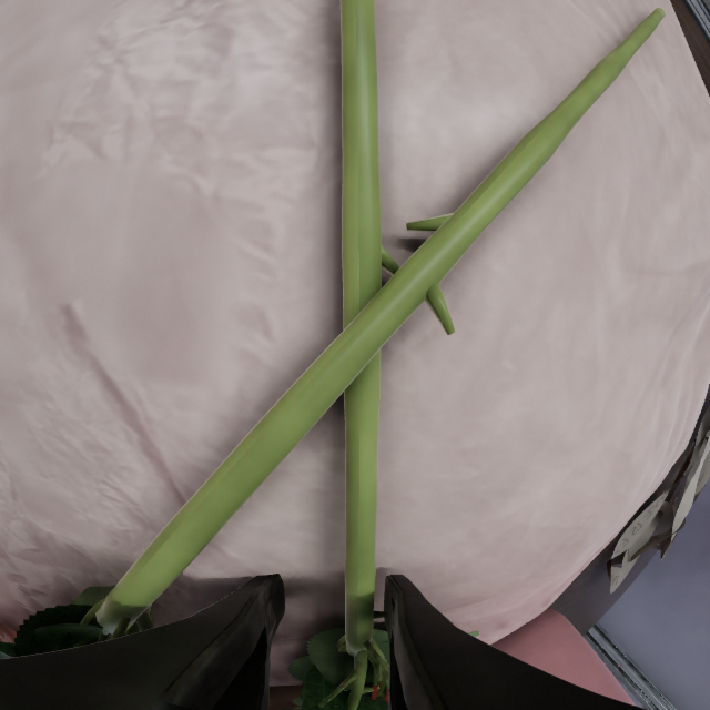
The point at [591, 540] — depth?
10.1 centimeters
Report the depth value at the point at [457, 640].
3.9 centimeters
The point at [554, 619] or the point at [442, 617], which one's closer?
the point at [442, 617]
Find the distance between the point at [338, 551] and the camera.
7.6 centimeters
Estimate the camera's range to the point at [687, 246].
8.2 centimeters
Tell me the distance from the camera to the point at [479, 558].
8.8 centimeters
